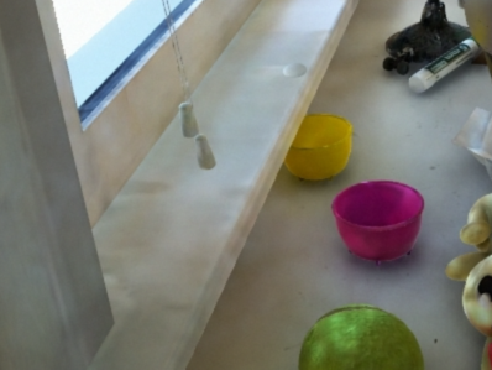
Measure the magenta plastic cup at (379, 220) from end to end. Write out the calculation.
Real span ≈ 5.6 cm
Endpoints: (338, 232), (422, 209)
Span in the image = √((422 − 338)² + (232 − 209)²) = 87 px
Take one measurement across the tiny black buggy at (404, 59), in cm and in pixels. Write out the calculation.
Real span ≈ 3.5 cm
Endpoints: (390, 70), (420, 48)
Span in the image = √((420 − 390)² + (70 − 48)²) = 37 px
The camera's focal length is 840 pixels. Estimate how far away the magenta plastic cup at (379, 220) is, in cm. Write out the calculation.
Depth = focal length × real span ÷ span in the image = 840 × 5.6 ÷ 87 = 54.1 cm
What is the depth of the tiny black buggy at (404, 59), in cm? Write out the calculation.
Depth = focal length × real span ÷ span in the image = 840 × 3.5 ÷ 37 = 79.5 cm
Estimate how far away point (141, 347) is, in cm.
41.4
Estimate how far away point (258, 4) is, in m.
0.836
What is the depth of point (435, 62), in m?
0.781
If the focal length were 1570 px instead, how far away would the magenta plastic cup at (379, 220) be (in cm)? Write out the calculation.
Depth = focal length × real span ÷ span in the image = 1570 × 5.6 ÷ 87 = 101.1 cm
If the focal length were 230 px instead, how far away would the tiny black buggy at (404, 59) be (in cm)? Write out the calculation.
Depth = focal length × real span ÷ span in the image = 230 × 3.5 ÷ 37 = 21.8 cm
